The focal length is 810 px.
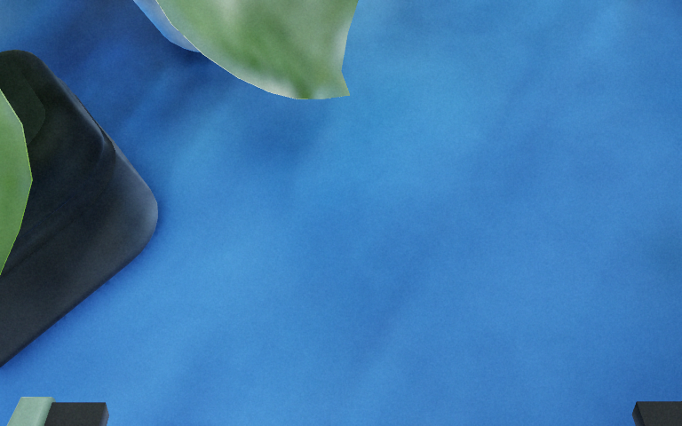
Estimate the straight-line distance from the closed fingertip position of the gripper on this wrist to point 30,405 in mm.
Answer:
51

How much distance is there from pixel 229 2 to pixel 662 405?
5.79 inches

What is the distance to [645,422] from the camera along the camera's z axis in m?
0.111

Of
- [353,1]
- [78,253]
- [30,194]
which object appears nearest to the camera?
[353,1]

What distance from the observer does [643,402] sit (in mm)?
114

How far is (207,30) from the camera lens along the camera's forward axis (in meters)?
0.202

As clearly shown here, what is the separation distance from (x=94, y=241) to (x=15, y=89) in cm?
6.9

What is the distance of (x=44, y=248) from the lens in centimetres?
31.0

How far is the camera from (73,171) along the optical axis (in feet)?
0.991

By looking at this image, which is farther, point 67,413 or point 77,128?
point 77,128

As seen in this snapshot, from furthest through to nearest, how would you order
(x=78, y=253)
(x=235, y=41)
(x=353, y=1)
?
(x=78, y=253), (x=353, y=1), (x=235, y=41)

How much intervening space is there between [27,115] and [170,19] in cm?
13.9

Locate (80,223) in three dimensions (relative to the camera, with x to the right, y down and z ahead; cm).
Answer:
(-10.0, 0.4, 31.3)

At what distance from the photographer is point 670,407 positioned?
11.3 centimetres

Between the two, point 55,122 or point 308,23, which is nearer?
point 308,23

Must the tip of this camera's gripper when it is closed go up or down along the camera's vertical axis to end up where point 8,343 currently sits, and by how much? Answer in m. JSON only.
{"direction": "down", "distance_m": 0.025}

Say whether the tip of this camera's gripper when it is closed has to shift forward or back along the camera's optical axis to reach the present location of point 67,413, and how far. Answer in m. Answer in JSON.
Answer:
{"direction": "back", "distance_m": 0.018}

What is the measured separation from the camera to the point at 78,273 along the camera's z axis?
1.063 feet

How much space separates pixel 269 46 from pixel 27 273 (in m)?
0.155

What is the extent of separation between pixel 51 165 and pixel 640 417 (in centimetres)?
23.8

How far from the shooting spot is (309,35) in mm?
223

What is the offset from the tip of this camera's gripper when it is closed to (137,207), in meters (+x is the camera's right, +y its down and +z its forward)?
(-0.087, -0.029, 0.200)

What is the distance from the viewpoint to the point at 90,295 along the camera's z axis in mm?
336

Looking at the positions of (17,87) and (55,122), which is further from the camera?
(17,87)

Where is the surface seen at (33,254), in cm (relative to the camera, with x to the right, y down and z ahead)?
(-11.7, 1.6, 30.8)

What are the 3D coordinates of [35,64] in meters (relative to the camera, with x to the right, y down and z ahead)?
(-0.126, -0.061, 0.335)

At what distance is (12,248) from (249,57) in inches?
5.78
